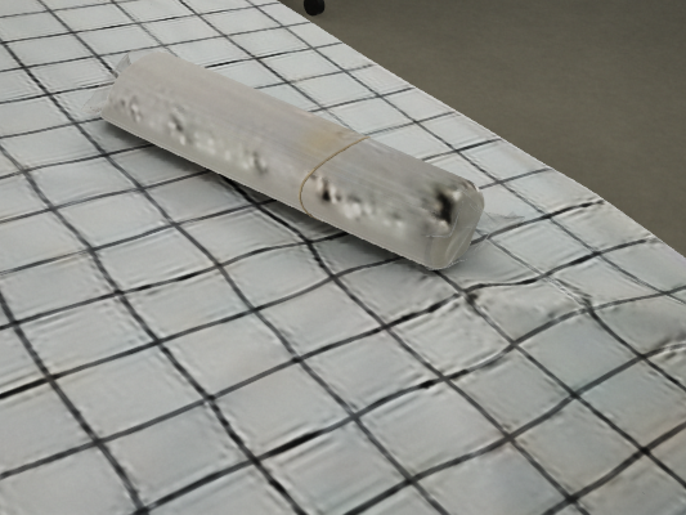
I want to know how far point (138,254) is from the camera. I need it in centimetres.
Approximately 46.3 centimeters.
Work out how far point (26,191) is from point (434,479). I need it in centimetres.
Approximately 25.8 centimeters.
how far away is point (434,479) from the camera in this shot
I need it in centimetres.
Approximately 37.3 centimeters.
What's the additional depth of point (270,358) compared with point (137,462) in centimetres?
Approximately 5.6 centimeters.
What's the z-distance of point (474,277) from the camera in centimetres?
Approximately 47.7 centimeters.
